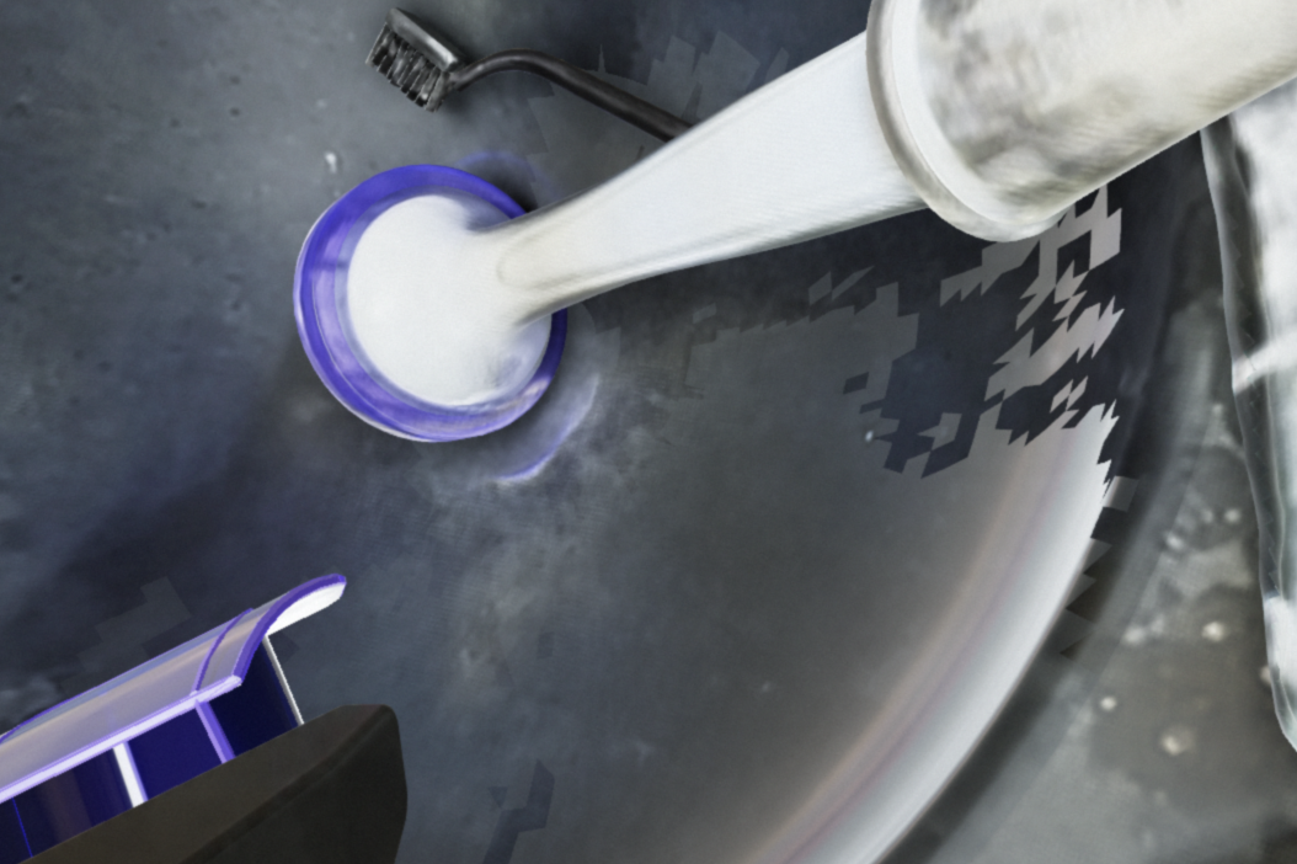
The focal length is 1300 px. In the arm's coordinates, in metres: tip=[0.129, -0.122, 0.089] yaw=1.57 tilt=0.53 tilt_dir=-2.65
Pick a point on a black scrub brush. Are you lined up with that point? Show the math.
Black scrub brush: pixel (412, 58)
Spot straight below the gripper: (1042, 704)
Error right in the picture ≈ -0.213 m
Error up in the picture ≈ 0.220 m
Picture right, in the arm's axes = (cos(yaw), sin(yaw)) = (cos(1.57), sin(1.57)) = (0.001, 1.000)
Picture up, in the arm's axes = (-sin(yaw), cos(yaw)) = (-1.000, 0.001)
Move = error right × picture right + error up × picture up = -0.213 × (0.001, 1.000) + 0.220 × (-1.000, 0.001) = (-0.220, -0.213) m
Target = tip + move = (0.129, -0.122) + (-0.220, -0.213) = (-0.091, -0.335) m
Length of the move = √((-0.220)² + (-0.213)²) = 0.306 m
Lined up (within 0.02 m)? 0.306 ≥ 0.02, so no
